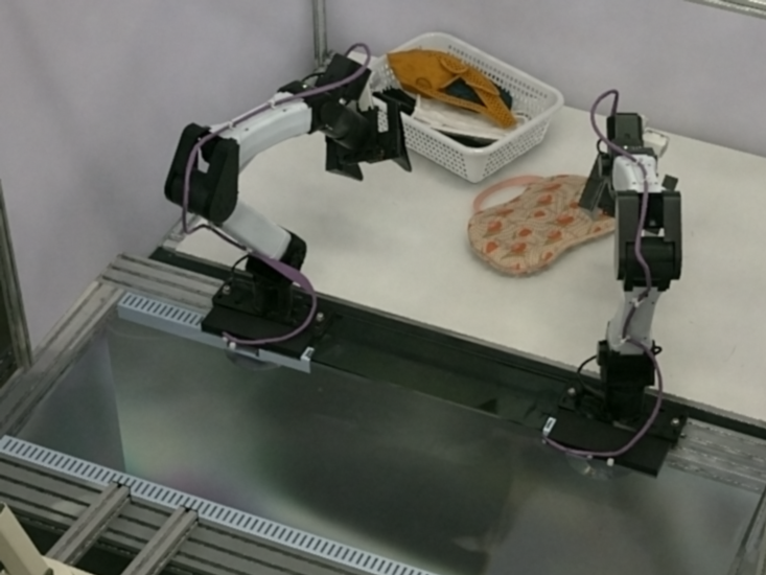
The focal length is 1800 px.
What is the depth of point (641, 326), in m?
2.67
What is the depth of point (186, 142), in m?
2.66
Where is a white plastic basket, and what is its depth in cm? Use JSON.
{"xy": [476, 166], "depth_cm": 323.7}
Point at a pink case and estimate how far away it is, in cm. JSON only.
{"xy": [509, 231], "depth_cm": 311.3}
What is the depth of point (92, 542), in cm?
258.3
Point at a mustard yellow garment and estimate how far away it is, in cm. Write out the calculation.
Location: (424, 70)
Edge pixels: (386, 57), (502, 101)
Apparent span = sqrt((502 - 386)^2 + (101 - 57)^2) = 124 px
Actual span: about 23.5 cm
Depth = focal length * actual span / apparent span = 1800 * 23.5 / 124 = 341.1 cm
